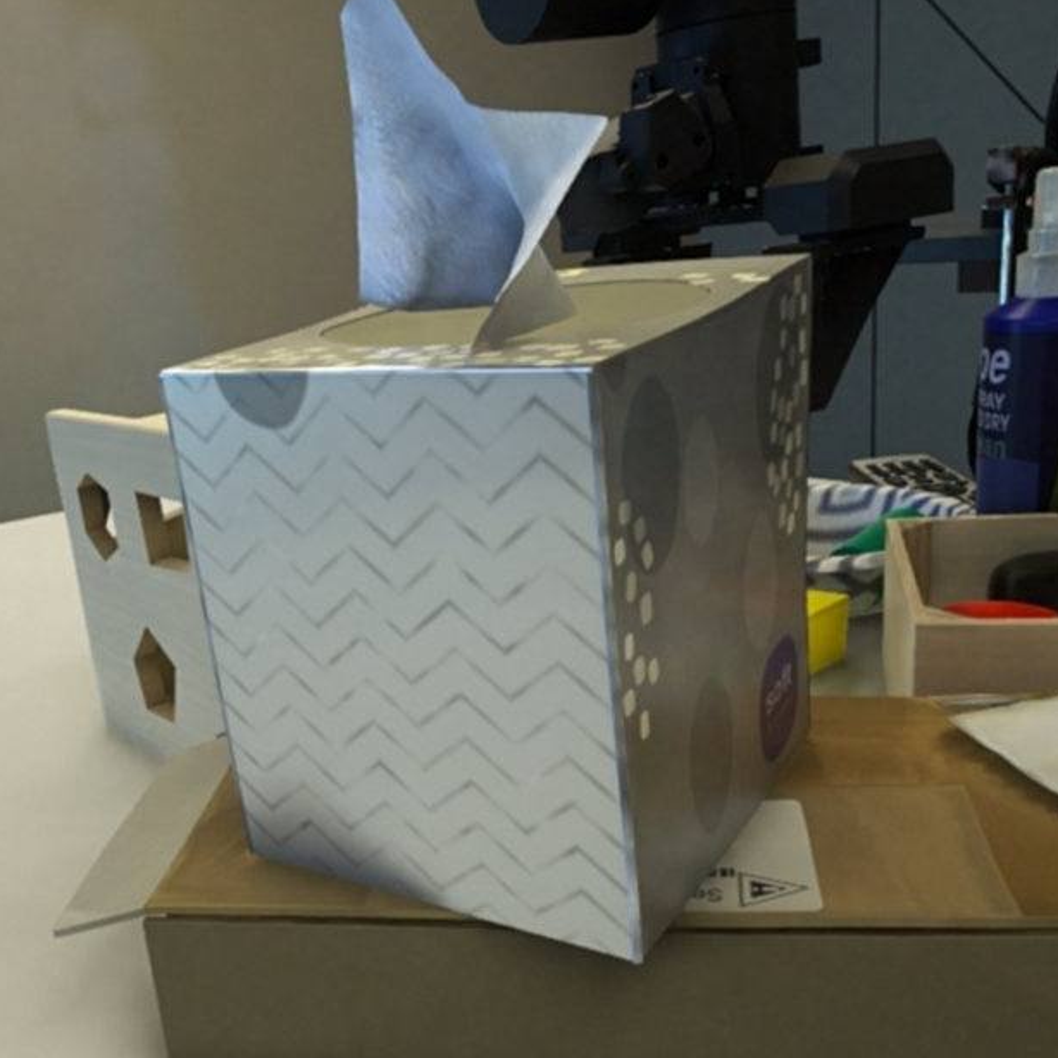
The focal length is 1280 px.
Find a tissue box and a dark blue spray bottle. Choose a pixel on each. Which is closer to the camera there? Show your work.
Tissue box: pixel (531, 574), depth ≈ 24.4 cm
Dark blue spray bottle: pixel (1039, 386), depth ≈ 49.5 cm
Comparison: 24.4 < 49.5
Closer to the camera: tissue box
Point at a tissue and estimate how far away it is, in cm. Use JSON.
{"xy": [476, 204], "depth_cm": 29.3}
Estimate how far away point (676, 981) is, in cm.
28.7
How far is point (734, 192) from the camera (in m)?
0.543
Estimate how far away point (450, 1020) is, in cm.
30.4
